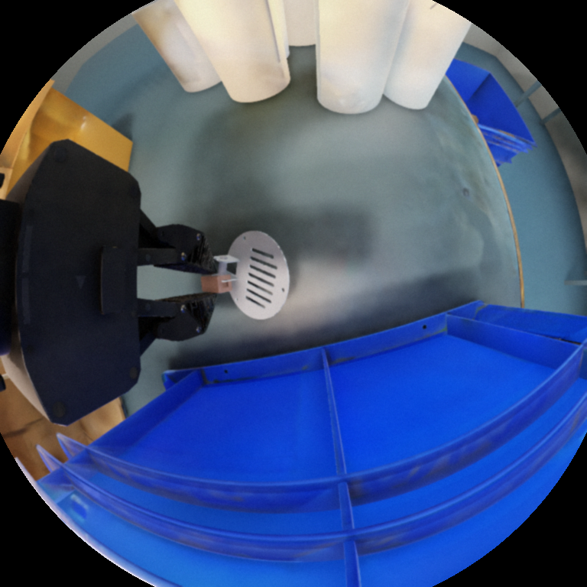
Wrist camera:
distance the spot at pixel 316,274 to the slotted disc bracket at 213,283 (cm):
10.1
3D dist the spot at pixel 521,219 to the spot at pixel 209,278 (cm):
178.4
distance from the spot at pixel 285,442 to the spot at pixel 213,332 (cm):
16.1
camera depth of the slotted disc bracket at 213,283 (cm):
17.9
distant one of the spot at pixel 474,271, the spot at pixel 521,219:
spot at pixel 521,219
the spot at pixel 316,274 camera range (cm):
22.4
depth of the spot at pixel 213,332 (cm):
23.6
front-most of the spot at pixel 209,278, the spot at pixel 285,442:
spot at pixel 285,442
